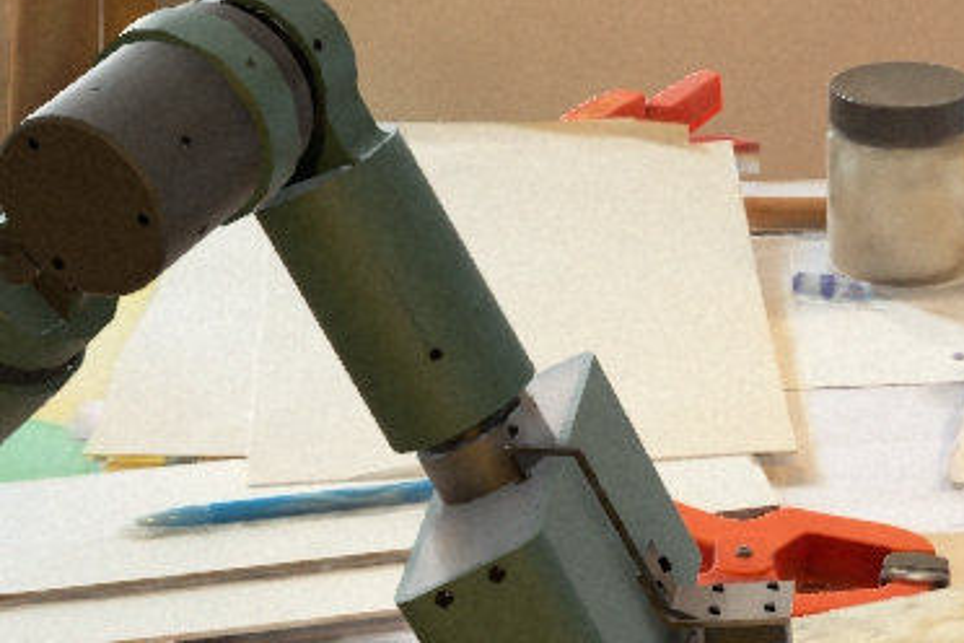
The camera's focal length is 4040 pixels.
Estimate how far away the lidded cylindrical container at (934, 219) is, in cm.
185.2
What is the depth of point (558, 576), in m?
1.089
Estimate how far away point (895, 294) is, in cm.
176.7
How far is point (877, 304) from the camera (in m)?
1.755
